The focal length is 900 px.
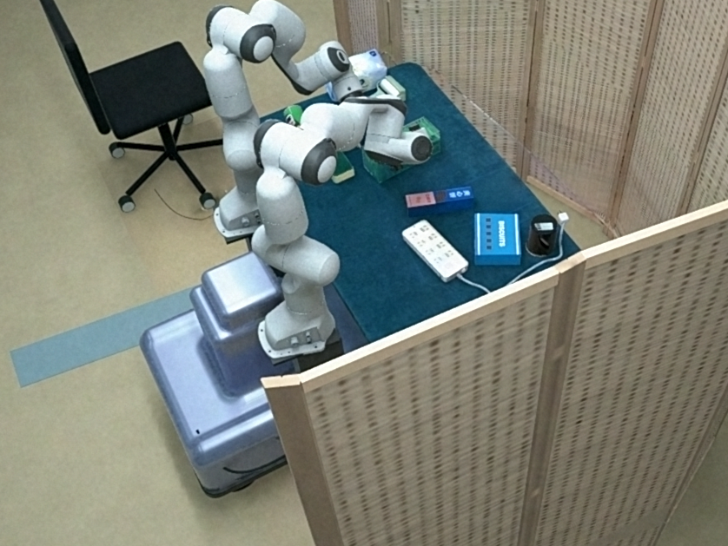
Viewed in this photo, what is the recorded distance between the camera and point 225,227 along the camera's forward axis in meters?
2.88

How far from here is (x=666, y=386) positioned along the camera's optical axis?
193.9cm

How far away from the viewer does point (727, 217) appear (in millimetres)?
1497

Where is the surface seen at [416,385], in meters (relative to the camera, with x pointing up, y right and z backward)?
(-0.189, 0.088, -1.496)

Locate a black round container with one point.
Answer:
[538,246]

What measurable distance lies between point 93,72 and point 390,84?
1.41 metres

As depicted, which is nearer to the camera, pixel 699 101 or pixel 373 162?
pixel 699 101

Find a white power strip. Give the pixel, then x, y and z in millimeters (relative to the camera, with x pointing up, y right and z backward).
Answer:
(449,268), at (13, 257, -2696)

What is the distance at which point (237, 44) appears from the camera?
94.44 inches

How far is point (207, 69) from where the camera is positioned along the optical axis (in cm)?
244.2

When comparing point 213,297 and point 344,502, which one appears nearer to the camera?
point 344,502

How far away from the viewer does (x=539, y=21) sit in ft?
10.73

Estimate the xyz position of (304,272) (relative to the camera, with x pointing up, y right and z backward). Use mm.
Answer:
(2, -153, -2308)

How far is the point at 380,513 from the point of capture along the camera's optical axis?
5.933ft

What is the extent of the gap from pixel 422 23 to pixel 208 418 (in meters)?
1.67

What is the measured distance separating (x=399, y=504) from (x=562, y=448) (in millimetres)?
414

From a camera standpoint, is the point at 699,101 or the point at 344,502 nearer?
the point at 344,502

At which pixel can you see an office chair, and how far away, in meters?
(135, 96), 3.733 meters

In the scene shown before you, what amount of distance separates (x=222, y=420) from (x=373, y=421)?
1451mm

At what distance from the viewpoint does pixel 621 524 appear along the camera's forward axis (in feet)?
8.35
